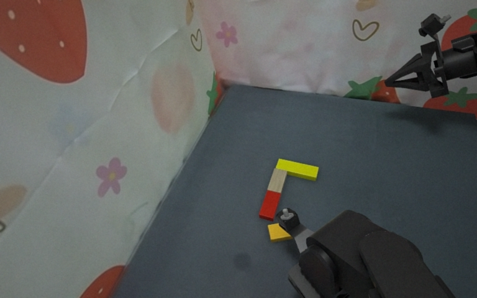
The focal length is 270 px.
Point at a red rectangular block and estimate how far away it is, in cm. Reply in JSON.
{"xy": [268, 211], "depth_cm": 55.6}
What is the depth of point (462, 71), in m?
0.495
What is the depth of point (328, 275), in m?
0.287
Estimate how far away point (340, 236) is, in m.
0.285
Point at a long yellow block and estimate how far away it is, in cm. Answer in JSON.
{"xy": [308, 171], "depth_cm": 61.3}
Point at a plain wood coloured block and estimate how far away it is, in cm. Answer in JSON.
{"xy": [280, 177], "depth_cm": 60.9}
